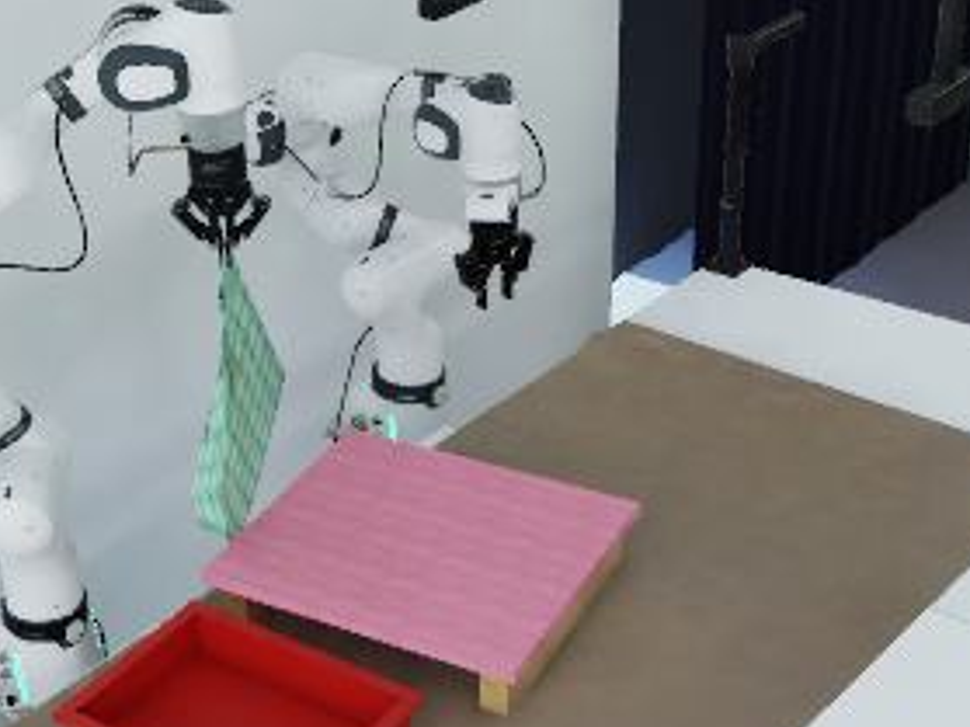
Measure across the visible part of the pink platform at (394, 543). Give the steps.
True size ≈ 47.5 cm
Endpoints: (274, 499), (580, 612)
Size in the image = √((580 − 274)² + (612 − 499)²) = 326 px
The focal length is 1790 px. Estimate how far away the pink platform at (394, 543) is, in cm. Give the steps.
Distance = focal length × true size ÷ size in the image = 1790 × 47.5 ÷ 326 = 260.8 cm
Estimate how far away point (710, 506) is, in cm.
272.5
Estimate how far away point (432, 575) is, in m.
2.46
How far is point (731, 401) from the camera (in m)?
2.99
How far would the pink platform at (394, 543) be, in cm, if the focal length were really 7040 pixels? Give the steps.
Distance = focal length × true size ÷ size in the image = 7040 × 47.5 ÷ 326 = 1025.8 cm
